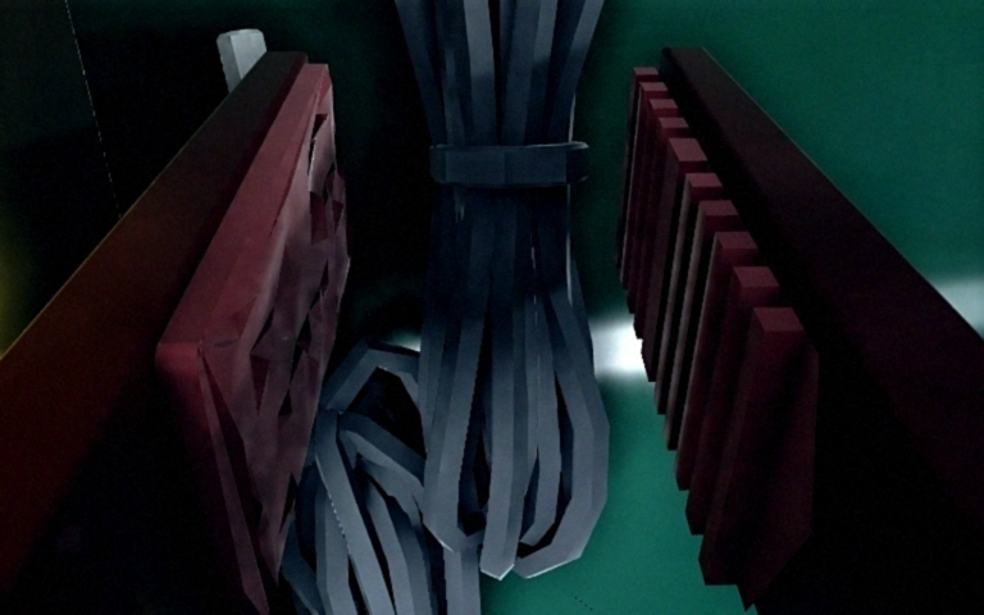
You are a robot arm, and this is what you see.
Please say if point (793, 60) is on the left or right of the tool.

Right.

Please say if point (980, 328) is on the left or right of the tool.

Right.

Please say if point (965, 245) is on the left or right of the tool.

Right.

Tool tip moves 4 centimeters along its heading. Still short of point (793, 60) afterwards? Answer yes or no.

No.

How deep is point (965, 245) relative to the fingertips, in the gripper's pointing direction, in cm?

Approximately 0.9 centimeters.

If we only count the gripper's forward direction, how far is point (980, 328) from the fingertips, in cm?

Approximately 0.5 centimeters.

